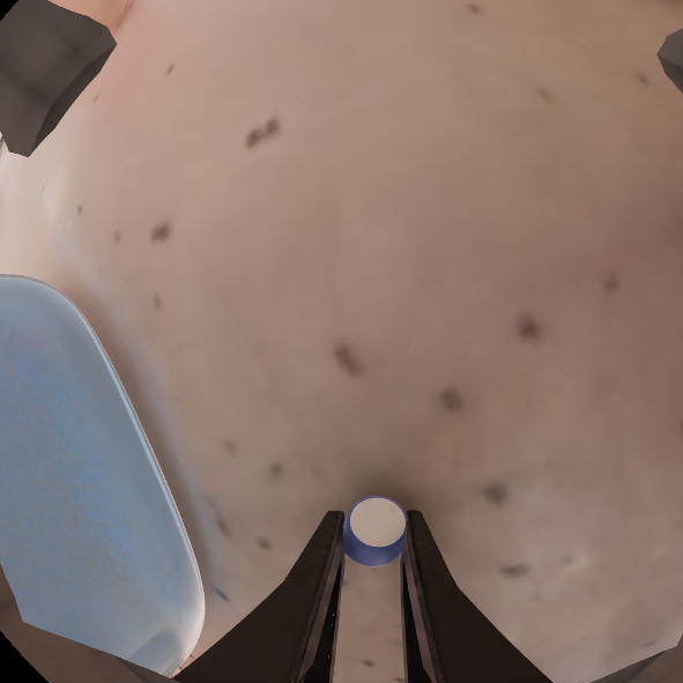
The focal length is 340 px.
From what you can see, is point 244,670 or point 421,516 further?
point 421,516

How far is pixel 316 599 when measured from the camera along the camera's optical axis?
2.08 inches

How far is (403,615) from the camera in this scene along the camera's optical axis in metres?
0.07

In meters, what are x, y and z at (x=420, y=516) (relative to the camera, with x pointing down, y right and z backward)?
(0.050, 0.021, -0.084)

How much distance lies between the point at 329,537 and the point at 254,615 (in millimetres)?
32

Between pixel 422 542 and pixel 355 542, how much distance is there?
0.058 ft

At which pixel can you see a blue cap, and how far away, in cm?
(375,531), 7.9 cm

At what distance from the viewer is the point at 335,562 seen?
7.0 cm

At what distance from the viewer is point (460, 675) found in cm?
3.1

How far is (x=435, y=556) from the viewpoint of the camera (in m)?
0.07

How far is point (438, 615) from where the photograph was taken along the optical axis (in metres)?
0.05

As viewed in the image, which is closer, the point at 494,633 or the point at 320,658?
the point at 494,633

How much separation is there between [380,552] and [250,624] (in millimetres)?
42

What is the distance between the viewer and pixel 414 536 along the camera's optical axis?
7.5 centimetres

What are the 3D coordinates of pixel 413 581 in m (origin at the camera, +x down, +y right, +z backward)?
(0.052, 0.014, -0.059)

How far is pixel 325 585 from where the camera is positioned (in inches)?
2.27

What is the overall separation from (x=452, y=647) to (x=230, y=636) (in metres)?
0.04

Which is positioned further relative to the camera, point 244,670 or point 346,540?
point 346,540
